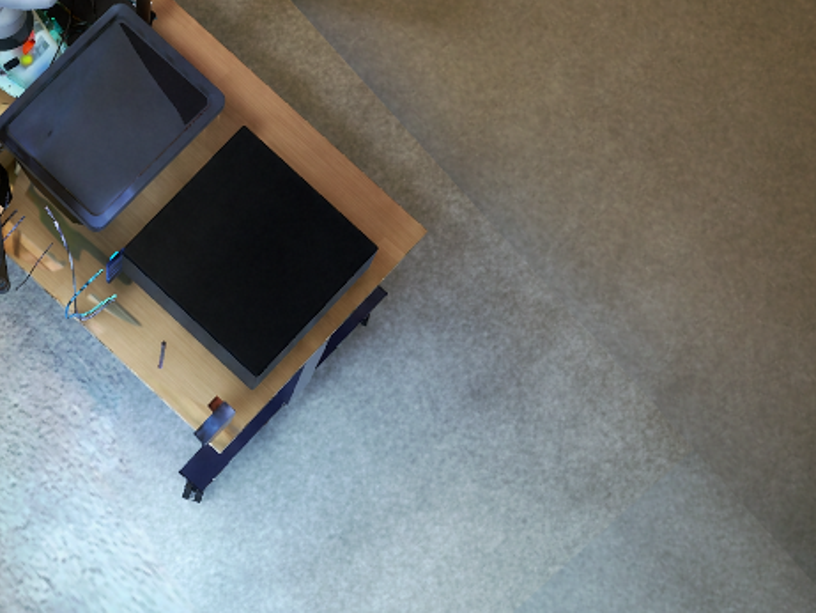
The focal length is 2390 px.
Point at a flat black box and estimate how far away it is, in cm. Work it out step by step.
Pixel: (216, 257)
Edge pixels: (181, 325), (311, 184)
Size in the image = sqrt((311 - 181)^2 + (325 - 184)^2) = 192 px
Actual size: about 36.4 cm
Depth = focal length * actual size / size in the image = 2390 * 36.4 / 192 = 453.1 cm
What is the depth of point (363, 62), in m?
5.546
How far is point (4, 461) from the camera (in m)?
5.284
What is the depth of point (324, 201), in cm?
452.3
